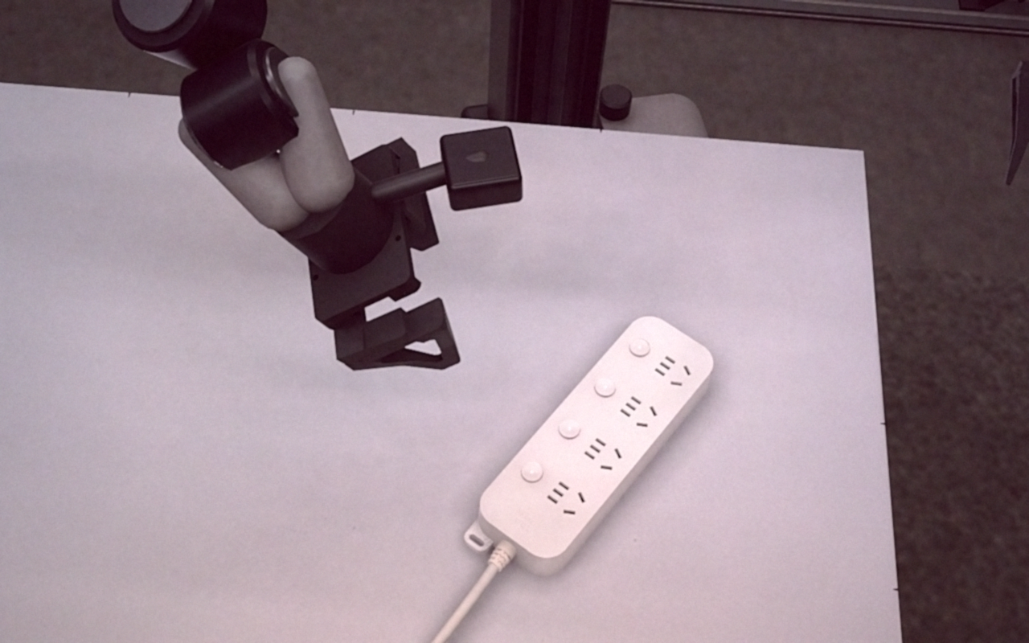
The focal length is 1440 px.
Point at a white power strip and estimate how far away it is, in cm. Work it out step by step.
Position in the image: (588, 443)
Edges: (549, 417), (630, 483)
Apparent size = √((630 − 549)² + (483 − 417)²) = 104 px
Actual size ≈ 7.2 cm
Distance from the camera = focal length × actual size / apparent size = 1440 × 7.2 / 104 = 99.7 cm
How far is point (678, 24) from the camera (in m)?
2.12
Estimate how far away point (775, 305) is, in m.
1.08
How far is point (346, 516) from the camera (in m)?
0.97
